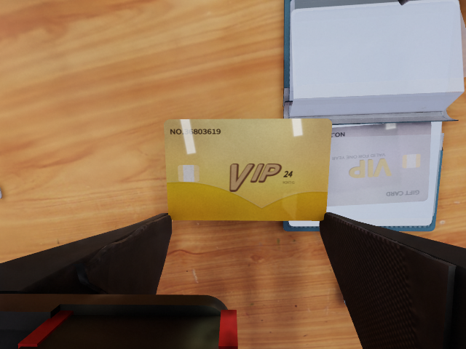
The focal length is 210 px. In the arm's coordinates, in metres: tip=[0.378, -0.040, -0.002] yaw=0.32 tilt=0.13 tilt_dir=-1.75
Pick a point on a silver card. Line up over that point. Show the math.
Silver card: pixel (392, 129)
Where the gripper would land: (246, 216)
Error right in the picture ≈ 0.095 m
Error up in the picture ≈ 0.062 m
Picture right, in the arm's axes = (cos(yaw), sin(yaw)) = (cos(0.32), sin(0.32)) = (0.949, 0.315)
Picture up, in the arm's axes = (-sin(yaw), cos(yaw)) = (-0.315, 0.949)
Move = error right * picture right + error up * picture up = 0.095 * (0.949, 0.315) + 0.062 * (-0.315, 0.949) = (0.071, 0.089) m
Goal = tip + move = (0.378, -0.040) + (0.071, 0.089) = (0.449, 0.049) m
Distance to move = sqrt(0.071^2 + 0.089^2) = 0.114 m
Lined up before the move (within 0.02 m)? 0.114 >= 0.02, so no
